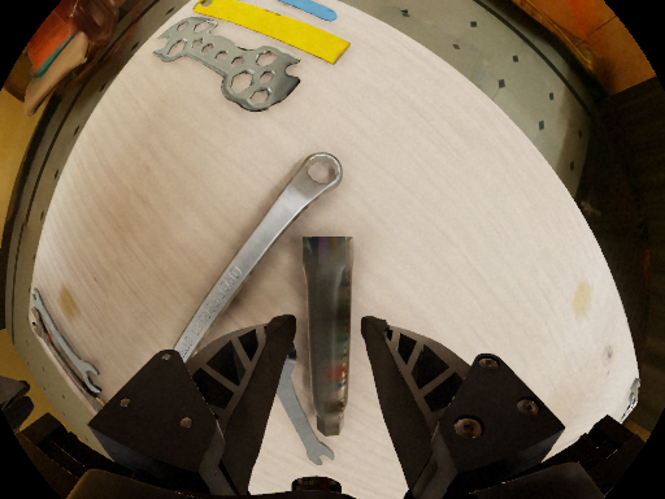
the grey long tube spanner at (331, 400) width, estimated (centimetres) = 2
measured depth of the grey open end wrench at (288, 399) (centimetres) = 14
